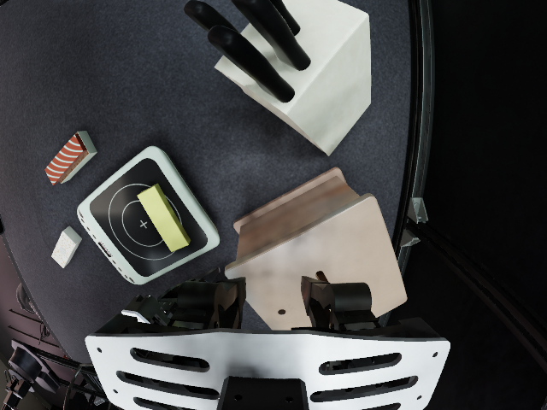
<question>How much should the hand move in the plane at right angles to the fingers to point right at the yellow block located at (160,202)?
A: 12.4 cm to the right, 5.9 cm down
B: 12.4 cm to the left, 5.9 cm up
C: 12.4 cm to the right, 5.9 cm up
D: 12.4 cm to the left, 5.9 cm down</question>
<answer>B: 12.4 cm to the left, 5.9 cm up</answer>
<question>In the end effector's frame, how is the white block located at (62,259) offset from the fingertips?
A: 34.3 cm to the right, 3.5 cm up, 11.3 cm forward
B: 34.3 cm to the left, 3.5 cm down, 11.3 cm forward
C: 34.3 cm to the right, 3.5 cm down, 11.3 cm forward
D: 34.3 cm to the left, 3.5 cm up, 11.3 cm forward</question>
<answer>B: 34.3 cm to the left, 3.5 cm down, 11.3 cm forward</answer>
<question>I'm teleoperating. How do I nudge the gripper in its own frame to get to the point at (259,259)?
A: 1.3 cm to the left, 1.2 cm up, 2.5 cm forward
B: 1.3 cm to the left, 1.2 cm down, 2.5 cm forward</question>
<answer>A: 1.3 cm to the left, 1.2 cm up, 2.5 cm forward</answer>
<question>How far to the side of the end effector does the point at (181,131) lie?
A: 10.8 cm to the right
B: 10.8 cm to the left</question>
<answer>B: 10.8 cm to the left</answer>
